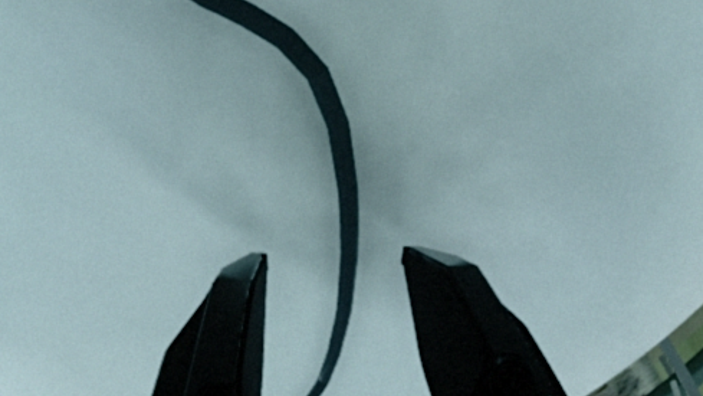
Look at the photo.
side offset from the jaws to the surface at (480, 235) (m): right by 0.047
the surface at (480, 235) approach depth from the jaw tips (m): 0.010
